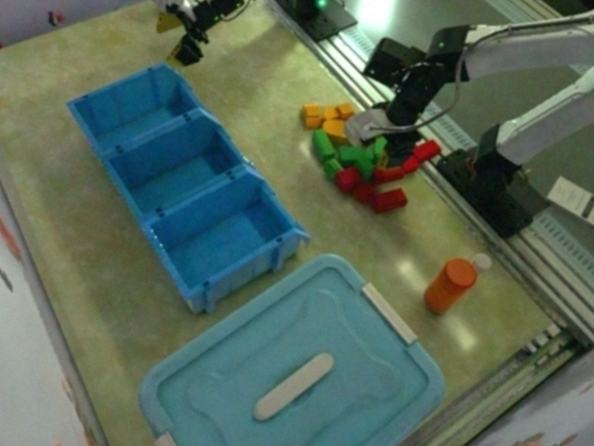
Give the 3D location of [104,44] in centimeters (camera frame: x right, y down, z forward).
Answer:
(-44.9, -41.6, 114.9)

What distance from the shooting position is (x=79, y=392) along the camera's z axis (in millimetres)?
765

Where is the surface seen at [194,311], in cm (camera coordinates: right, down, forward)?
(-16.9, 14.3, 85.1)

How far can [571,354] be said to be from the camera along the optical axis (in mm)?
945

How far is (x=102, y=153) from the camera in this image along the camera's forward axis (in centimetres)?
87.1

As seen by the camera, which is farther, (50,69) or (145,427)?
(50,69)

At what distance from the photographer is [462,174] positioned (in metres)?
1.03

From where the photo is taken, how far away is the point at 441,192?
1.05m

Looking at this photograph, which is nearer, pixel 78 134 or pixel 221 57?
pixel 78 134

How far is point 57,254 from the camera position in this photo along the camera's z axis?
896mm

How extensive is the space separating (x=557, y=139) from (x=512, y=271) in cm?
26.8

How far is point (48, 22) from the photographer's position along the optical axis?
1.20 metres

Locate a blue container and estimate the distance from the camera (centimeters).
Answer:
(231,217), 95.8 centimeters

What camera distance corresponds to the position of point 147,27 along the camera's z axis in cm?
118.8

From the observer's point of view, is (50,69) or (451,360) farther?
(50,69)

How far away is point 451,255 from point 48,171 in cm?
78.2

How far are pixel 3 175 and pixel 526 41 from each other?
93.1cm

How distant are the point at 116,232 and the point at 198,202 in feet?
0.61
